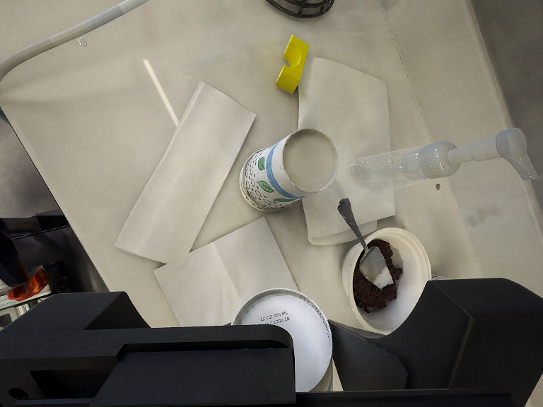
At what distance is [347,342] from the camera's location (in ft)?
0.329

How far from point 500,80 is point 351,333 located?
0.459 meters

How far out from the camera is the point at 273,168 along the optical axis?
191mm

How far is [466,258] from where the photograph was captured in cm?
43.9

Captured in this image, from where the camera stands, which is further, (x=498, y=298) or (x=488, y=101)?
(x=488, y=101)

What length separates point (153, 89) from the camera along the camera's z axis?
263 mm

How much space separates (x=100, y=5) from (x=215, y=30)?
134 millimetres

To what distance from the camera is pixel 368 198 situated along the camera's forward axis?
348mm

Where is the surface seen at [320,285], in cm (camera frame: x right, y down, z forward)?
(7.8, 12.9, 32.5)

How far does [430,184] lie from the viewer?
41.4 cm

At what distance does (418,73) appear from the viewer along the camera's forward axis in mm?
395

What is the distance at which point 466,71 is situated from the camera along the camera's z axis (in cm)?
33.8

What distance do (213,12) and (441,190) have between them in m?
0.516

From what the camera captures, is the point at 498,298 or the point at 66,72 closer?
the point at 498,298

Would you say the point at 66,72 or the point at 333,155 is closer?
the point at 333,155

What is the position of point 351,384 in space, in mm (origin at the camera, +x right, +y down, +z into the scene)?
(38, 88, 99)

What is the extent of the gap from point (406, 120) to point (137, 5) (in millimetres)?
444

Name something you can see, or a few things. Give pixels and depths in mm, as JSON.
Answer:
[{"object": "metal serving utensil", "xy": [371, 258], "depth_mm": 311}, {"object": "folded white napkin", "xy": [175, 192], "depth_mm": 257}, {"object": "yellow arch block", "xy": [295, 52], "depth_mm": 302}, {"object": "clear pump bottle", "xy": [376, 169], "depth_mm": 302}]
